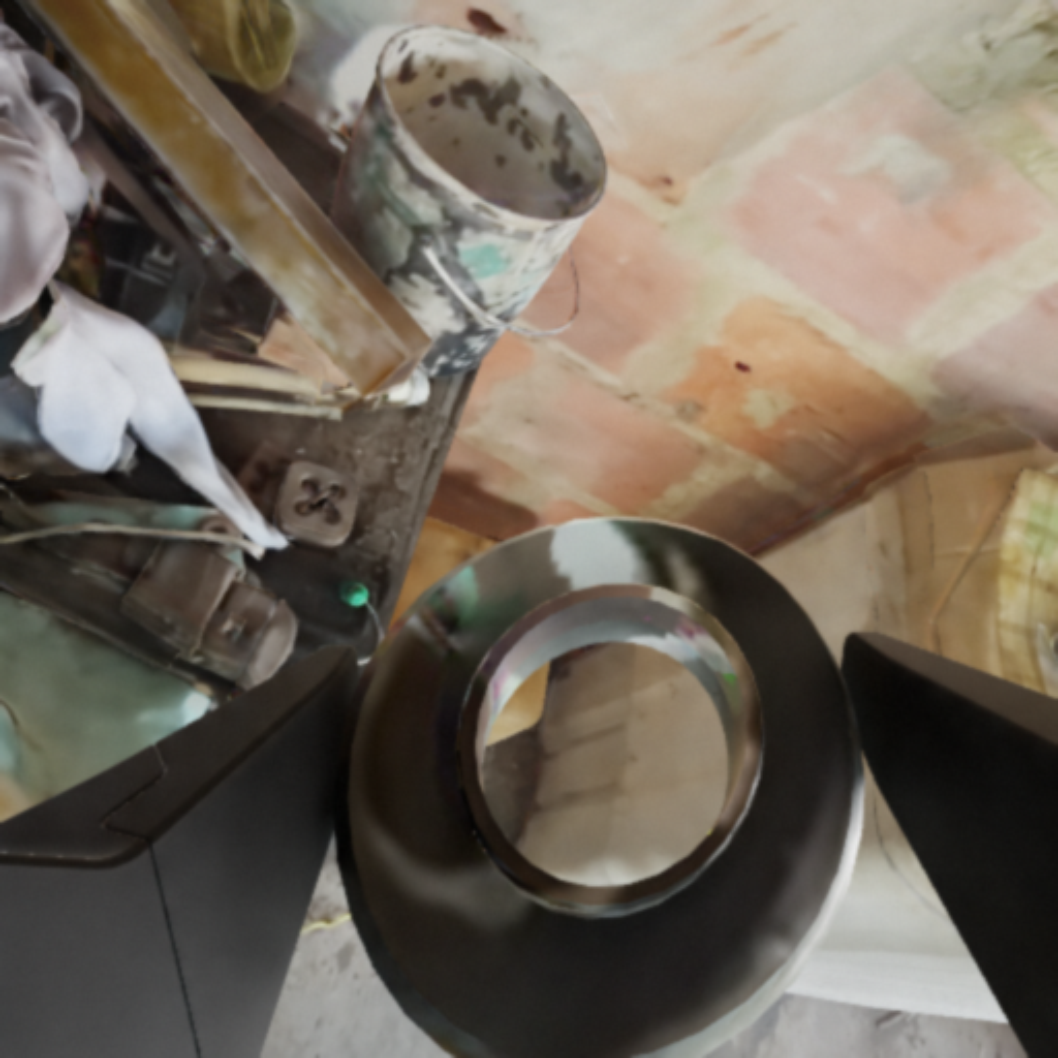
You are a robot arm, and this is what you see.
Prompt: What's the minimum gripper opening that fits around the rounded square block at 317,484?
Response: 4.7 centimetres

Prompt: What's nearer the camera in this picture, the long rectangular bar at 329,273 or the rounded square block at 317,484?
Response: the long rectangular bar

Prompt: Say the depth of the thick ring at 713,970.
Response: 8.6 centimetres

